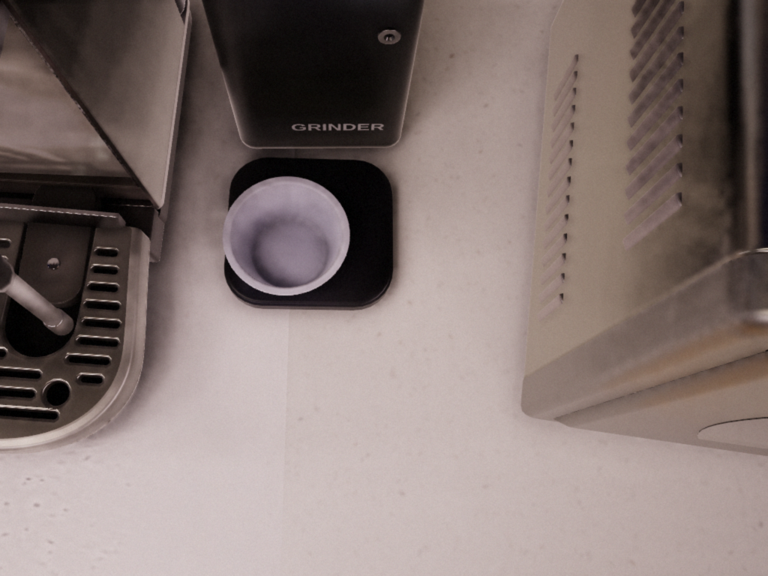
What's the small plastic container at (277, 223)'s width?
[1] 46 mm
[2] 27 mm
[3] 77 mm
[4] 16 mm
[3]

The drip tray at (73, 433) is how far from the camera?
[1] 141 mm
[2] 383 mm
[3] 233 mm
[2]

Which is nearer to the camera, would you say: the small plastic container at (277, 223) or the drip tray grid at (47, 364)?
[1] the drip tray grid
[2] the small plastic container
[1]

